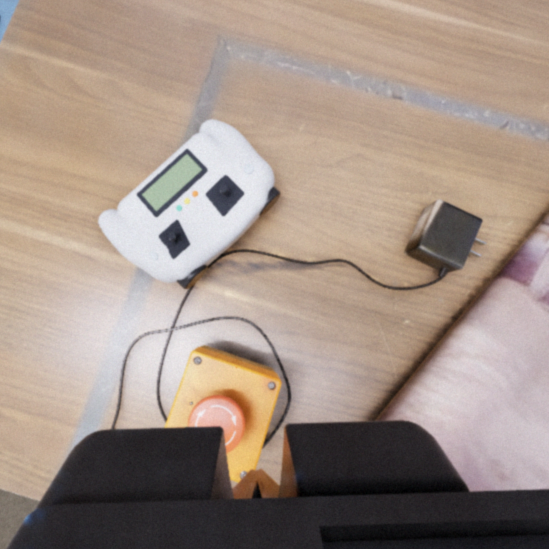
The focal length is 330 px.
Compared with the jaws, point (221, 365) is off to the left.
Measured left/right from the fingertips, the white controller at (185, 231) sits 2.2 in to the left.
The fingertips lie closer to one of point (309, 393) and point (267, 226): point (309, 393).
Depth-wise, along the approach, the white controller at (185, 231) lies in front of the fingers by 6.6 in.
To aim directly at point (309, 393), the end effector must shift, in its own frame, down.
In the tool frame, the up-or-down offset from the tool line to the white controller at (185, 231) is 2.9 in up.
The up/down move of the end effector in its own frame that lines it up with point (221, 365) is 0.4 in down.
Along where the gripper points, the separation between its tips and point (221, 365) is 3.9 in.
